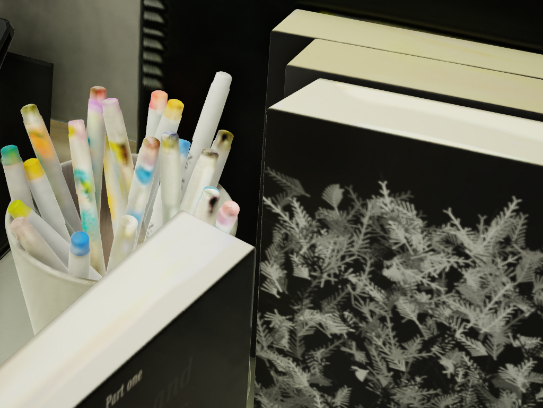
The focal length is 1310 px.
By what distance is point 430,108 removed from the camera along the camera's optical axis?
0.530 metres

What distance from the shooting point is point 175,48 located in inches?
25.15

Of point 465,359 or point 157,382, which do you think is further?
point 465,359

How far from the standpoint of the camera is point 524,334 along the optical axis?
1.798 ft

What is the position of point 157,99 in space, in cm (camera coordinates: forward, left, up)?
(64.0, 5.6, 5.1)

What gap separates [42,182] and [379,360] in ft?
0.589

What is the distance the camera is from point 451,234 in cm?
53.0

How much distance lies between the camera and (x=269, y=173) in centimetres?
54.1

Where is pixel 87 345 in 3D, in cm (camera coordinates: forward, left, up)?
(40.2, 5.6, -4.3)

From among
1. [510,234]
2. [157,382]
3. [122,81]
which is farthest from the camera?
[122,81]

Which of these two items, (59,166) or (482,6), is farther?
(59,166)

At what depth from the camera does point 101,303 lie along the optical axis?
0.419 metres

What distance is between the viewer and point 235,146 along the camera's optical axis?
657 millimetres

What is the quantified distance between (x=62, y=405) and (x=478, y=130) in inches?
8.53

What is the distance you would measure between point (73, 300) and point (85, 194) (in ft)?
0.244

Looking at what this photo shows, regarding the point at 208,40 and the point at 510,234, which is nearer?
the point at 510,234

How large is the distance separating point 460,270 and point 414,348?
5.1 cm

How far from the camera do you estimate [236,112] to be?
0.645 m

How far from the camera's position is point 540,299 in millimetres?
535

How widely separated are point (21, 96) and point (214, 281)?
39.7cm

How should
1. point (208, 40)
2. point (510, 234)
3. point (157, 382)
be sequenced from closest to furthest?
point (157, 382) < point (510, 234) < point (208, 40)

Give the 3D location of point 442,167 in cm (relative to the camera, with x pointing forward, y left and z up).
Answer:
(51.3, -6.7, 1.4)

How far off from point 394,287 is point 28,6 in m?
0.361
